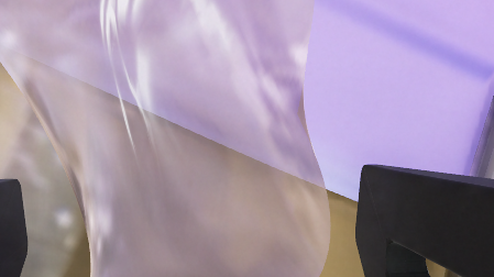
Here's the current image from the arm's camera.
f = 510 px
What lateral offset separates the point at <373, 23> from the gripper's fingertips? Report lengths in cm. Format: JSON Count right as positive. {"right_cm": 3.5}
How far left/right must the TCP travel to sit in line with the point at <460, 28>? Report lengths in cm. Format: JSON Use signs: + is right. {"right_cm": 5.3}
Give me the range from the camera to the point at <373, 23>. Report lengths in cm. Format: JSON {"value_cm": 10.1}
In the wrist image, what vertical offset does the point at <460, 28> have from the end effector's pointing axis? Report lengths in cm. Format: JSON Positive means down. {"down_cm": -2.7}
